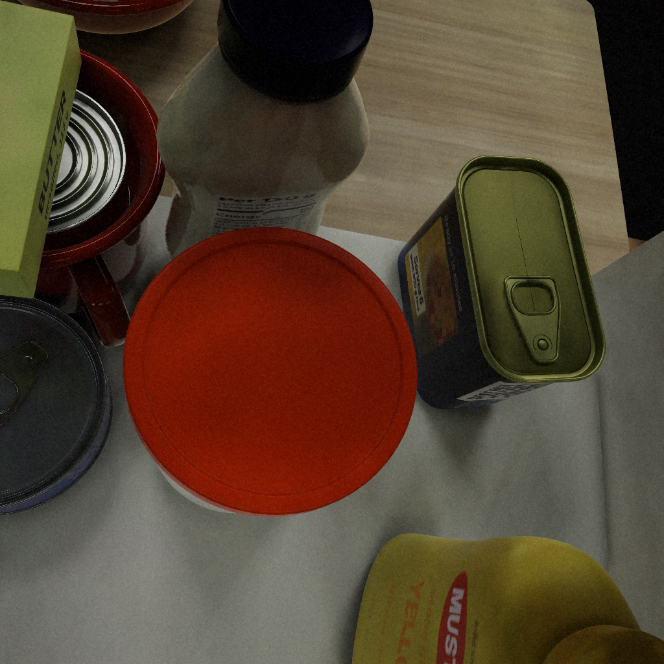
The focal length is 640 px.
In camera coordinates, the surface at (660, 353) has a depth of 30.8 cm.
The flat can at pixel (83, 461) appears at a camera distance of 25.5 cm.
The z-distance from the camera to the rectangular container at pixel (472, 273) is 25.6 cm.
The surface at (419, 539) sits 26.4 cm from the camera.
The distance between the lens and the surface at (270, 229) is 20.3 cm.
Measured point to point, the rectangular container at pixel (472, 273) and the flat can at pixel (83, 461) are 17.3 cm apart.
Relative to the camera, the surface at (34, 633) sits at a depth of 25.3 cm.
